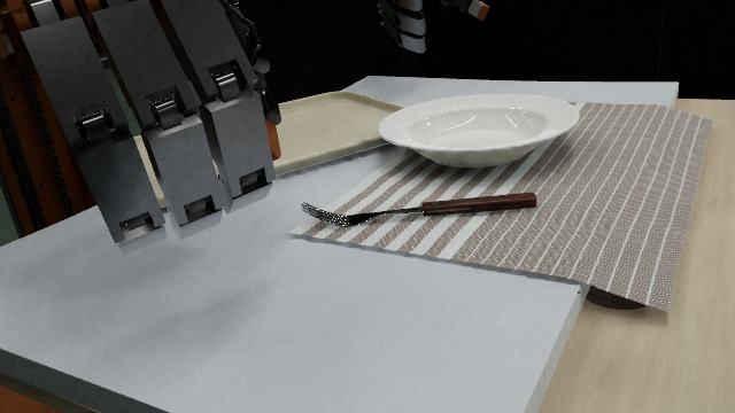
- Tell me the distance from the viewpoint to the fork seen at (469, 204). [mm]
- roughly 543 mm
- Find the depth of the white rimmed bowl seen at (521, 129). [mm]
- roughly 716 mm
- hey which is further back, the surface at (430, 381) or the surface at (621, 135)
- the surface at (621, 135)
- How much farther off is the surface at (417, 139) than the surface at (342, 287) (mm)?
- roughly 254 mm
